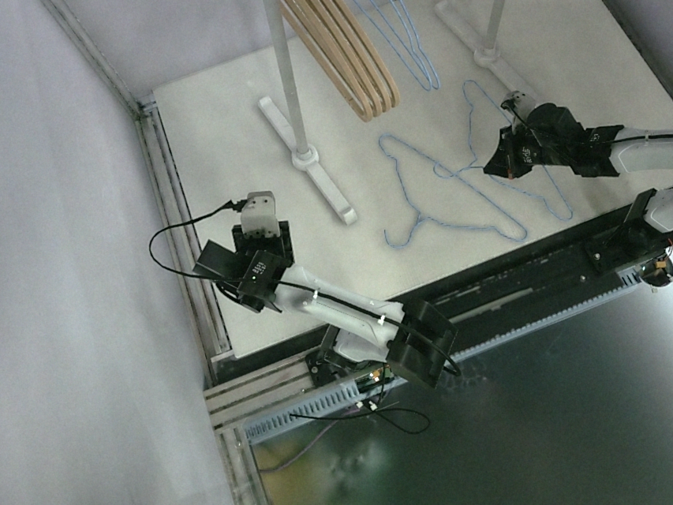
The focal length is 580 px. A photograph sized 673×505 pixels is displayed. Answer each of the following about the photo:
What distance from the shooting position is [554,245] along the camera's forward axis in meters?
1.21

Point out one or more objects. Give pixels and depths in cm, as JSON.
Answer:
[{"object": "clothes rack", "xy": [298, 142], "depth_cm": 123.5}, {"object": "beige hanger", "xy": [342, 65], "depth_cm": 88.2}]

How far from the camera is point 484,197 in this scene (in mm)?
1248

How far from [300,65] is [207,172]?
34.8 centimetres

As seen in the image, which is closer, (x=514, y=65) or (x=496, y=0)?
(x=496, y=0)

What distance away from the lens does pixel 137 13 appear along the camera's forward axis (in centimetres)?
122.5

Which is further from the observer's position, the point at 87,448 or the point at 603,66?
the point at 603,66

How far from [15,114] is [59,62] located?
31.8 centimetres

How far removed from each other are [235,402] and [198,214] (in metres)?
0.42

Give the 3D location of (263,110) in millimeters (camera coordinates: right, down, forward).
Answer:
(-170, -331, 1360)

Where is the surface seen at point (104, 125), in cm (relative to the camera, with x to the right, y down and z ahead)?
(-46.7, -25.5, 119.2)

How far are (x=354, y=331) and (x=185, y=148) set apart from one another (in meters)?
0.77

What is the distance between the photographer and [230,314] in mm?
1212

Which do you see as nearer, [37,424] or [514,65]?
[37,424]

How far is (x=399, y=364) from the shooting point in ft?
2.39

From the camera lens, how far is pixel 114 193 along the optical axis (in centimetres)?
108.8

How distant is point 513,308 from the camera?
1.16 metres

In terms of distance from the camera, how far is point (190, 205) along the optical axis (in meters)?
1.31
